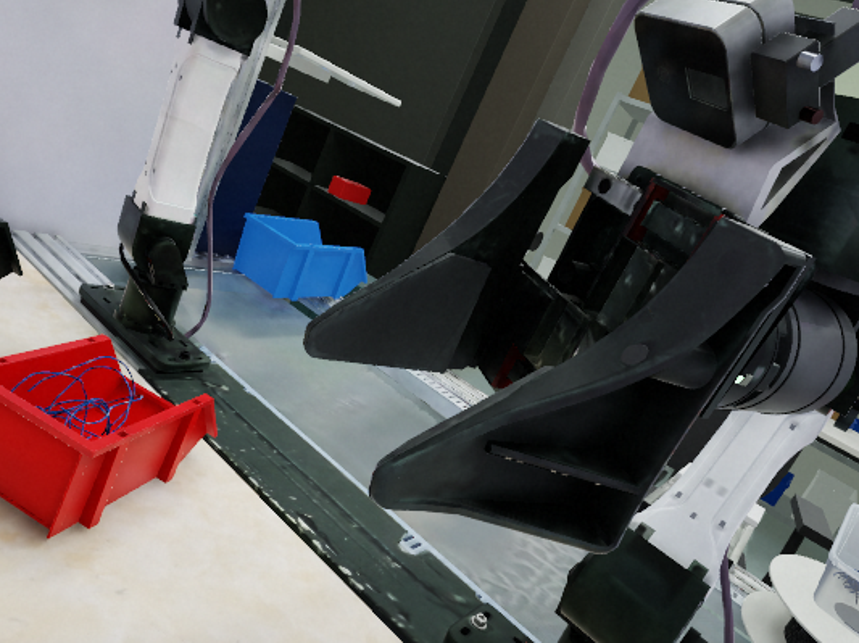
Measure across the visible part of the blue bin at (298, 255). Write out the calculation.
Actual span ≈ 25.5 cm
Opposite edges: (236, 253), (365, 267)
Apparent span = √((365 - 236)² + (267 - 253)²) = 130 px
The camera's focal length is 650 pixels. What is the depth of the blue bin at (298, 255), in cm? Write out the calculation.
Depth = focal length · actual span / apparent span = 650 · 25.5 / 130 = 127.5 cm
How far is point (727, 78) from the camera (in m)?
0.185
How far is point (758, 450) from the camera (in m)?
0.474
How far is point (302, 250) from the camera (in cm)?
115.9
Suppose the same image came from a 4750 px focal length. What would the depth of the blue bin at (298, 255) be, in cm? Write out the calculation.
Depth = focal length · actual span / apparent span = 4750 · 25.5 / 130 = 931.7 cm
